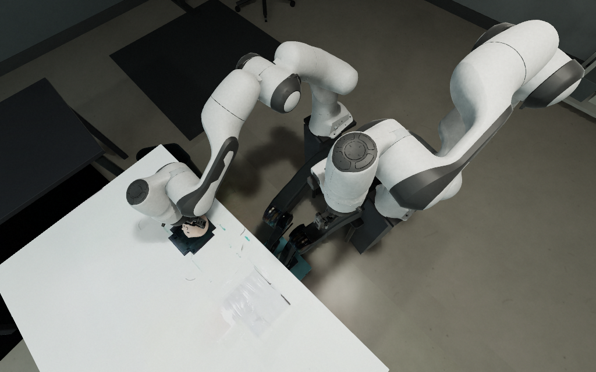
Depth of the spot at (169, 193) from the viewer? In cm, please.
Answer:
~72.1 centimeters
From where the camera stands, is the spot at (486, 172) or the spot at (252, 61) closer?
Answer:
The spot at (252, 61)
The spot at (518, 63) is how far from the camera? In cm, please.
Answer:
~44.5 centimeters
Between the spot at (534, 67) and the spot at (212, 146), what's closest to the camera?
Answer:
The spot at (534, 67)
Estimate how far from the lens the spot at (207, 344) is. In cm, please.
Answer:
~86.1 centimeters
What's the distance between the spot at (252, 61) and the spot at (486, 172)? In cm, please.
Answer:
~190.5 centimeters
